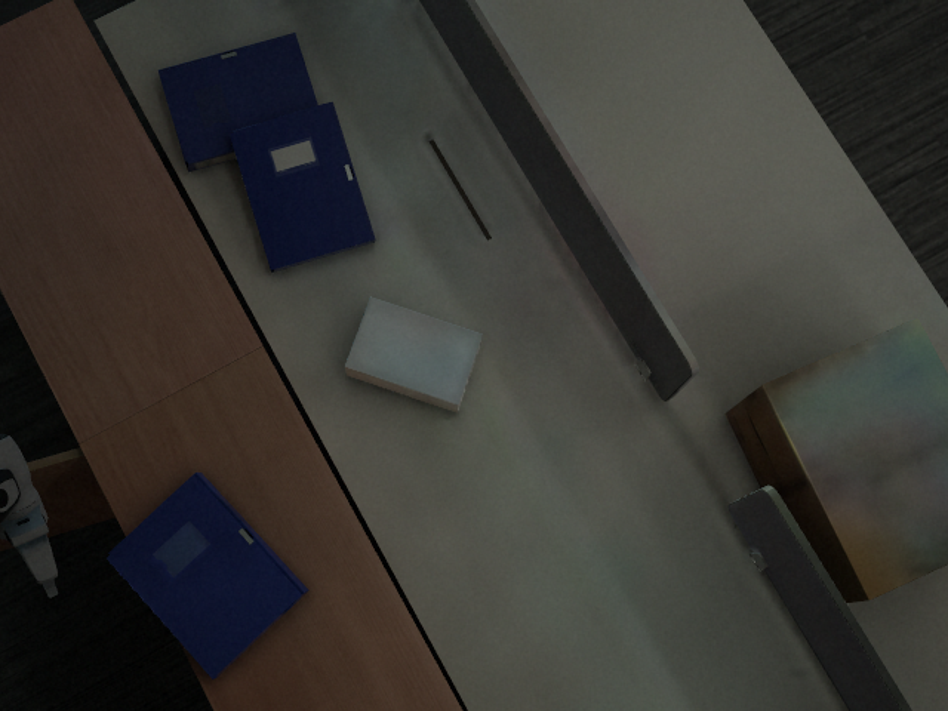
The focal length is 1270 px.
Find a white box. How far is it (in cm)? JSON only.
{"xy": [442, 360], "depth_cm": 264.5}
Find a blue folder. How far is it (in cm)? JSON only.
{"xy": [319, 172], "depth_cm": 275.3}
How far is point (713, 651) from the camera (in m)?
2.60
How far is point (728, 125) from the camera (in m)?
2.87
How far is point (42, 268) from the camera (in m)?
2.60
